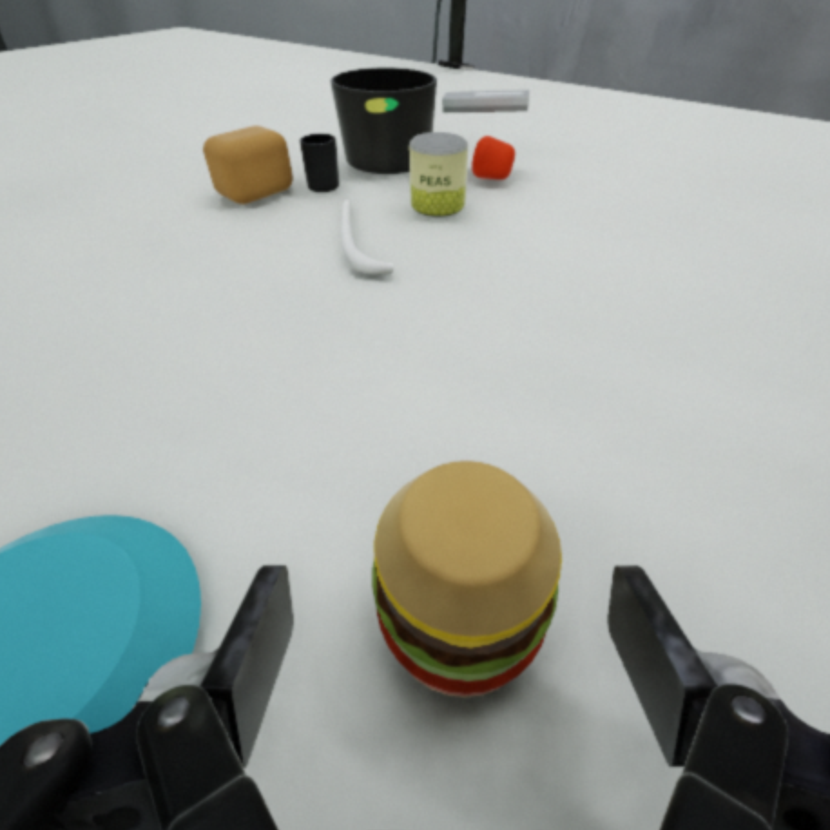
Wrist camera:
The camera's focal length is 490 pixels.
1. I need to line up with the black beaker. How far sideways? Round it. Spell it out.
left by nine centimetres
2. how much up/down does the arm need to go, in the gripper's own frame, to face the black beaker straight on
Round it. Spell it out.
up by fourteen centimetres
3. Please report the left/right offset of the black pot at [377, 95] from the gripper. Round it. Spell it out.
left by five centimetres
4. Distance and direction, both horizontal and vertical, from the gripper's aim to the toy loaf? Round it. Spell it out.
left by fourteen centimetres; up by fifteen centimetres
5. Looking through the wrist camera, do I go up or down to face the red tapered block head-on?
up
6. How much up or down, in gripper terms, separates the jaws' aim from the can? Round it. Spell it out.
up by fourteen centimetres
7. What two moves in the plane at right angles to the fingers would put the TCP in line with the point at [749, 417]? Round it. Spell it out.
right by fourteen centimetres; up by one centimetre
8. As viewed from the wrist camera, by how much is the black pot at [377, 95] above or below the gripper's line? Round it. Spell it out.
up by twenty centimetres
